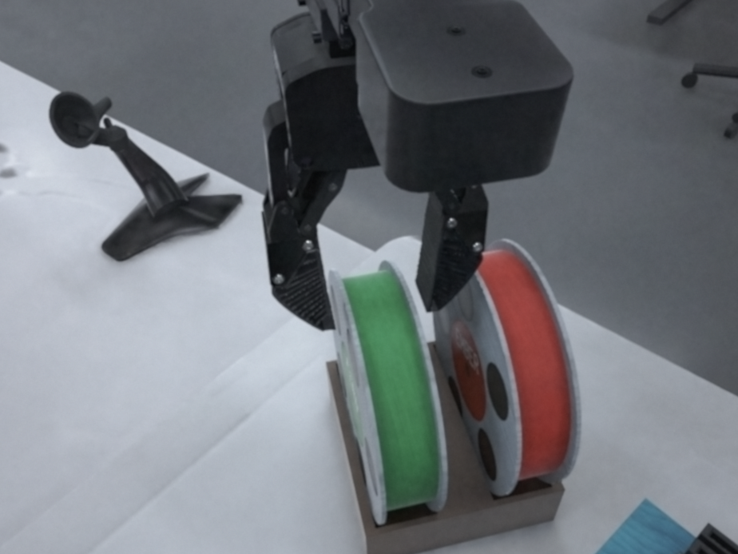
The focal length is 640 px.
shallower of the surface at [171, 287] and the surface at [234, 161] = the surface at [171, 287]
the surface at [275, 328] → the black scanner stand at pixel [71, 116] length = 32.3 cm
estimated depth of the black scanner stand at pixel [71, 116] = 70.2 cm
closest to lens, the surface at [122, 224] or the surface at [336, 302] = the surface at [336, 302]
